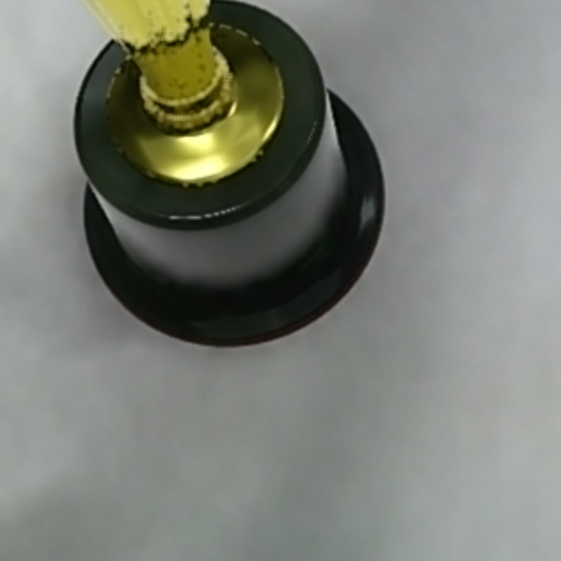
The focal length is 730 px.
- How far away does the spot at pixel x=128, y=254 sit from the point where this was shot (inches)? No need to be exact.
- Around 4 inches.
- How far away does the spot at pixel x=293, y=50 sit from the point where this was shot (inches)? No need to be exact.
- It's 4 inches away.
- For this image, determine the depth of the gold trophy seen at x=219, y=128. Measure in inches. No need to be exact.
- It's roughly 3 inches from the lens.
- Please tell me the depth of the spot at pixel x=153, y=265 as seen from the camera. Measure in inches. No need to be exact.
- Its depth is about 4 inches.
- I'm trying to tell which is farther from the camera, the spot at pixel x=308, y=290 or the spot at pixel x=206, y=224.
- The farther one is the spot at pixel x=308, y=290.
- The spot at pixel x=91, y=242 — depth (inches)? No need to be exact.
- Roughly 5 inches.
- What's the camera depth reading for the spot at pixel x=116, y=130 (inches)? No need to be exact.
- Looks like 3 inches.
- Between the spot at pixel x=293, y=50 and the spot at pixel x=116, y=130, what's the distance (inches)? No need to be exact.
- It comes to 1 inch.
